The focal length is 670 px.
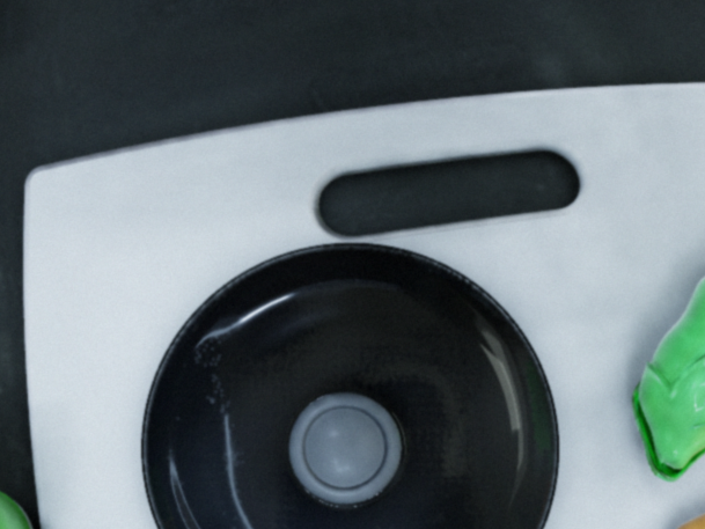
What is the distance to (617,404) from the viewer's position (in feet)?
0.59

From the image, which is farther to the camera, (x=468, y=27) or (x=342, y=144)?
(x=468, y=27)

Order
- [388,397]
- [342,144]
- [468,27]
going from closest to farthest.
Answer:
[388,397]
[342,144]
[468,27]

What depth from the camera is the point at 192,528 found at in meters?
0.16

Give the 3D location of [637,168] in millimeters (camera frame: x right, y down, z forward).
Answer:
(93, -32, 203)

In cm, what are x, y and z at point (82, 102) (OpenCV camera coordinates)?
(-9.6, -5.9, 22.1)

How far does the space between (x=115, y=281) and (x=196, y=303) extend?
2.7cm

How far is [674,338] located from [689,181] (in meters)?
0.07

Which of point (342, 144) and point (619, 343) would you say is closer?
point (619, 343)

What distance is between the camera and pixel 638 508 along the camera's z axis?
0.17 m

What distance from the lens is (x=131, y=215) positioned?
20.2cm

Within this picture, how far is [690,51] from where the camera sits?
0.737 feet

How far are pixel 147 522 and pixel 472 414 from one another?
0.317ft

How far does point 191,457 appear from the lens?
0.555 feet

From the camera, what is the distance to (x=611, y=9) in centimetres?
23.0

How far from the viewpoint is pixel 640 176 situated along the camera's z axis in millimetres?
202

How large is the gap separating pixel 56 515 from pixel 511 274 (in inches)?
6.05

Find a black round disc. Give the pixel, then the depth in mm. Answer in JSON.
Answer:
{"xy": [342, 438], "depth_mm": 153}
